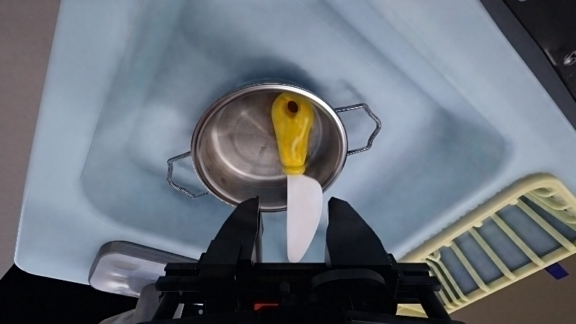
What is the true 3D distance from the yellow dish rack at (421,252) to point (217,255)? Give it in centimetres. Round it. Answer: 17
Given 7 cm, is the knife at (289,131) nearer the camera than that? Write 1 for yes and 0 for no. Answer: 0
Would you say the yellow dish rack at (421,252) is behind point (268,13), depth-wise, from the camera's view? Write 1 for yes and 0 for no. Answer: 1
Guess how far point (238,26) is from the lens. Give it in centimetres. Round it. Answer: 14
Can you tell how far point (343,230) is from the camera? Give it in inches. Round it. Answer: 4
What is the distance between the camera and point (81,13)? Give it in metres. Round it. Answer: 0.08
